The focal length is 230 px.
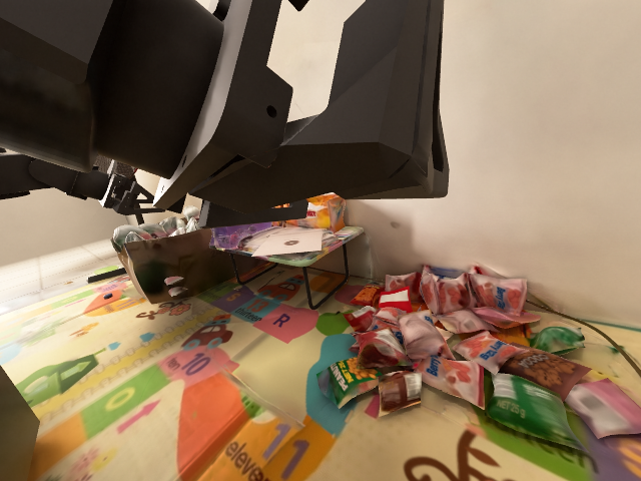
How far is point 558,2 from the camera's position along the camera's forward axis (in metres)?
0.414

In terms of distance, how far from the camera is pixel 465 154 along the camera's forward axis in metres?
0.545

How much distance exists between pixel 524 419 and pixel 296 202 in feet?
1.456

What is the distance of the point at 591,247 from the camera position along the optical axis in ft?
1.589

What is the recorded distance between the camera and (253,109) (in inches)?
1.73

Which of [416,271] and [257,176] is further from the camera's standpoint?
[416,271]

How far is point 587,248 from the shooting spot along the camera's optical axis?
19.20 inches

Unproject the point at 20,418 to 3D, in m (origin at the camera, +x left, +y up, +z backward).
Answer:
(0.496, -0.291, -0.330)

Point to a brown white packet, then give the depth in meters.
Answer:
(390, 387), 0.390 meters

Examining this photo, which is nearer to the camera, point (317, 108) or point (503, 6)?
point (503, 6)

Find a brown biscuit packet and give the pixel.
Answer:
(538, 369)

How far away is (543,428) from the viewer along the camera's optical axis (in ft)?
1.097

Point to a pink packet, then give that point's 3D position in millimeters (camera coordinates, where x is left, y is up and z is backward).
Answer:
(597, 405), at (-387, -234, -357)

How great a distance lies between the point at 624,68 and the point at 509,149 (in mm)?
162

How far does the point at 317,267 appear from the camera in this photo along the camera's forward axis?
92.0 cm

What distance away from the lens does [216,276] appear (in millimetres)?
889

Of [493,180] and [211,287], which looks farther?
[211,287]

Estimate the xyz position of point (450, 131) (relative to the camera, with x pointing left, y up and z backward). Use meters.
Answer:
(-0.288, 0.249, -0.547)

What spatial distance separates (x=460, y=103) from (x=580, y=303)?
1.602 feet

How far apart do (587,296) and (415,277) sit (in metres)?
0.321

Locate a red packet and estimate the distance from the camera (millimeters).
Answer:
(401, 298), 613 millimeters
